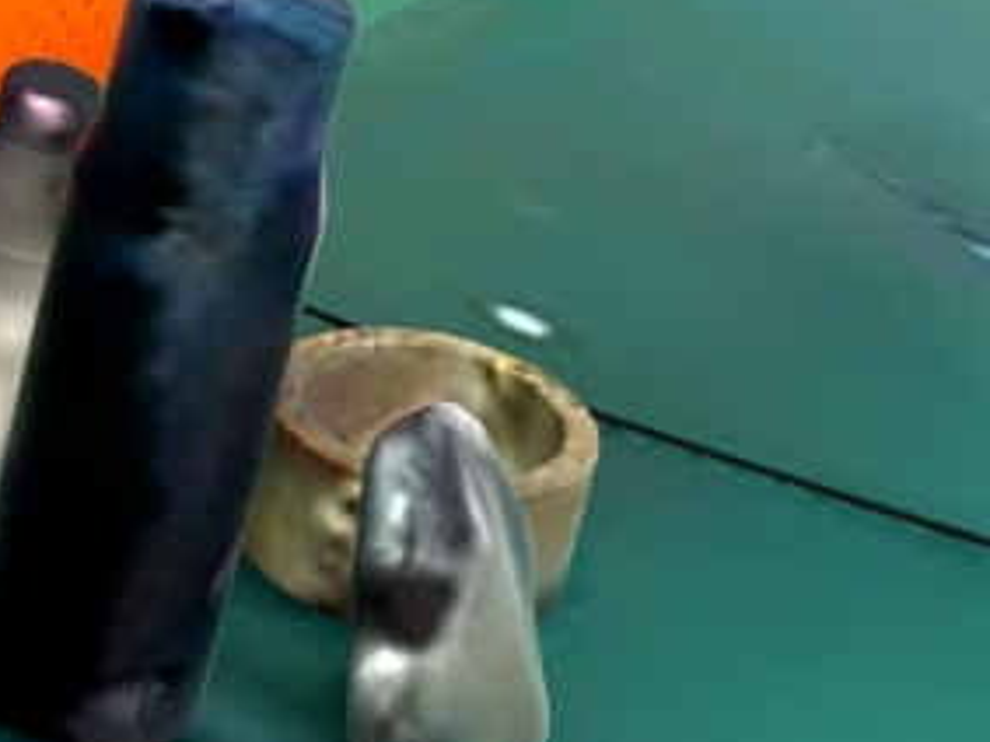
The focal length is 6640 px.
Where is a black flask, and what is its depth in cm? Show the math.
Pixel: (215, 117)
Edge pixels: (35, 318), (283, 380)
Size in the image = √((283 - 35)² + (380 - 318)²) = 256 px
Physical size ≈ 6.5 cm
Depth = focal length × physical size / size in the image = 6640 × 6.5 / 256 = 168.6 cm
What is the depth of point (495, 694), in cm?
170.0
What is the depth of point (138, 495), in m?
1.68
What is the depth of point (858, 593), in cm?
188.2
